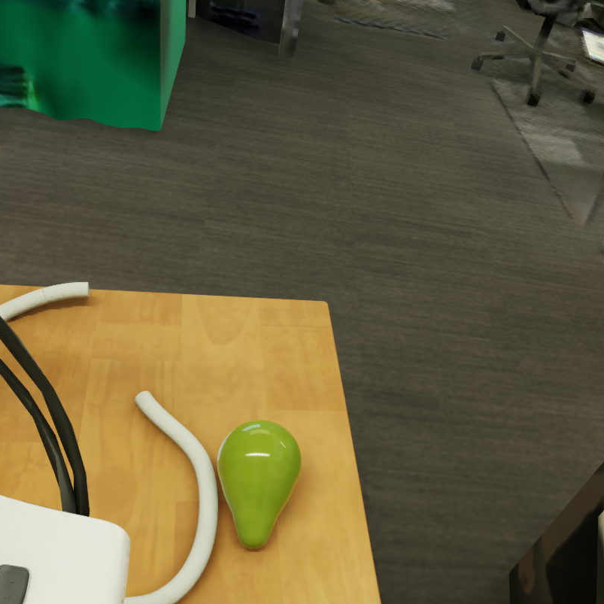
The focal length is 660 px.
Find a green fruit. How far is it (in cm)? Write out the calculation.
Pixel: (267, 479)
Opposite edges: (233, 515), (278, 424)
Apparent size = √((278 − 233)² + (515 − 424)²) = 102 px
Actual size ≈ 7.4 cm
Depth = focal length × actual size / apparent size = 660 × 7.4 / 102 = 47.9 cm
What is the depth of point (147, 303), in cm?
64.1
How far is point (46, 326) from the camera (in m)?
0.596
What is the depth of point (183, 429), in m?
0.533
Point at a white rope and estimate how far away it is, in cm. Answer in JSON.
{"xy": [183, 579], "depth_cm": 45.1}
